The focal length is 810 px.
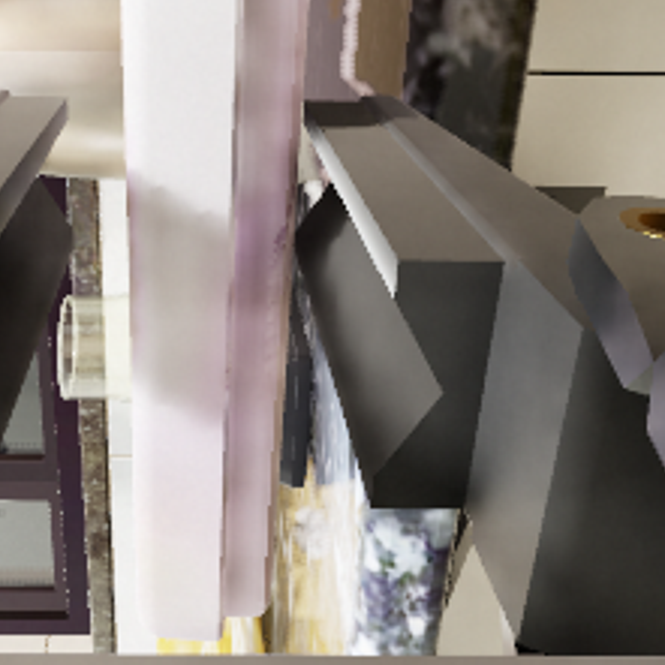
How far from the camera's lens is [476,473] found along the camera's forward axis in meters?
0.066

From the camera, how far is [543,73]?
583 millimetres

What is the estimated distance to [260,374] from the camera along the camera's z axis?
105 millimetres

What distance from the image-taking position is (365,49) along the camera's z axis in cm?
17.7

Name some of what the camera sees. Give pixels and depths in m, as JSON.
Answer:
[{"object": "white kitchen scale", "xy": [233, 127], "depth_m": 0.086}]

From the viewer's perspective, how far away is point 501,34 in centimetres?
13.9

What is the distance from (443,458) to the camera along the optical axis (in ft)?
0.218

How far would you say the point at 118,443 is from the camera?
680 mm

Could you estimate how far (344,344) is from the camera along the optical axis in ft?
0.269

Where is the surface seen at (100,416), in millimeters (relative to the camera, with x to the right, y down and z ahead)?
(-195, 68, 661)

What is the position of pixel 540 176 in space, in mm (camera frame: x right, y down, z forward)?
(150, -120, 620)
